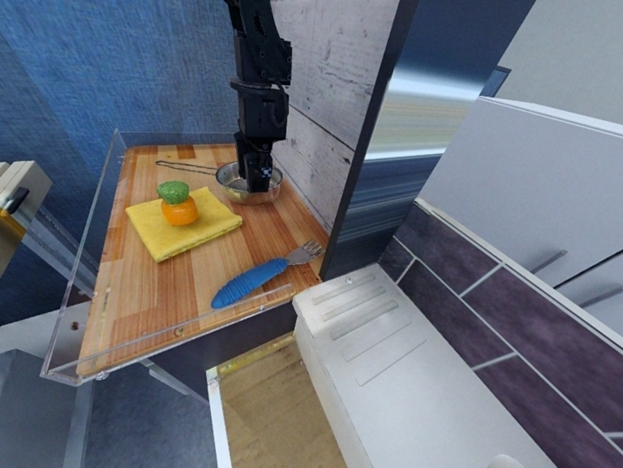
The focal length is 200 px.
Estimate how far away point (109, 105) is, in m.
0.375
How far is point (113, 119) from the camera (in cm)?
39.1
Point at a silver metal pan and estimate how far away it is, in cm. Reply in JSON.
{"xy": [238, 187], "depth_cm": 33.4}
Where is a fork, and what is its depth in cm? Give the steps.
Pixel: (272, 268)
Edges: (211, 303), (317, 244)
Apparent size = √((317 − 211)² + (303 − 244)²) = 121 px
Actual size ≈ 13.6 cm
Depth = focal length × actual size ÷ apparent size = 200 × 13.6 ÷ 121 = 22.5 cm
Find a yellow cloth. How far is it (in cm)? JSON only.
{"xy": [181, 240], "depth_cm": 22.8}
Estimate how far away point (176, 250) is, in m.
0.218
